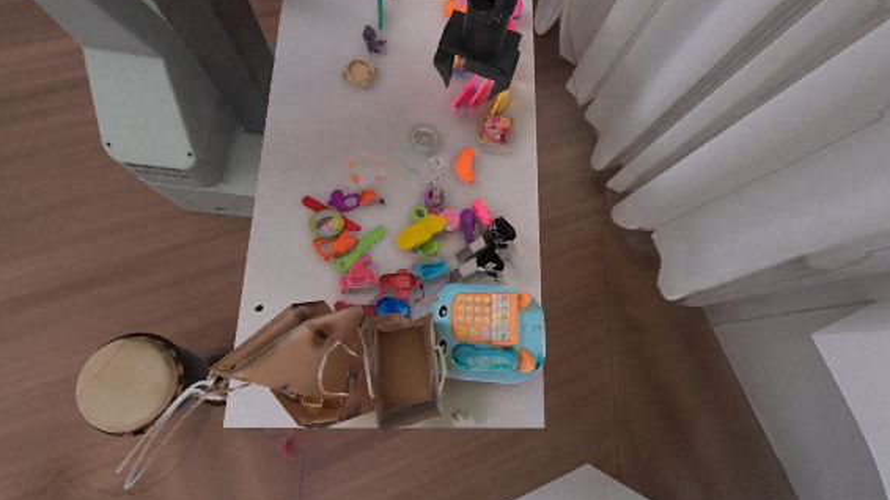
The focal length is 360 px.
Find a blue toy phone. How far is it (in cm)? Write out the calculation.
Pixel: (499, 324)
Opposite edges: (484, 381), (491, 286)
Span in the image = sqrt((491 - 484)^2 + (381 - 286)^2) = 95 px
Physical span ≈ 14.1 cm
Depth = focal length * physical span / span in the image = 360 * 14.1 / 95 = 53.4 cm
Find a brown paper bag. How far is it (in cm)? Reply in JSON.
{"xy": [279, 341], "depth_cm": 35.4}
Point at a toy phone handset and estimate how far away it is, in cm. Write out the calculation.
Pixel: (497, 360)
Opposite edges: (452, 358), (516, 361)
Span in the image = sqrt((516 - 452)^2 + (361 - 358)^2) = 64 px
Physical span ≈ 8.9 cm
Depth = focal length * physical span / span in the image = 360 * 8.9 / 64 = 50.1 cm
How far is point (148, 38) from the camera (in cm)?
77.7
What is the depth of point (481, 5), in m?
0.43
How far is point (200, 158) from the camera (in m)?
0.90
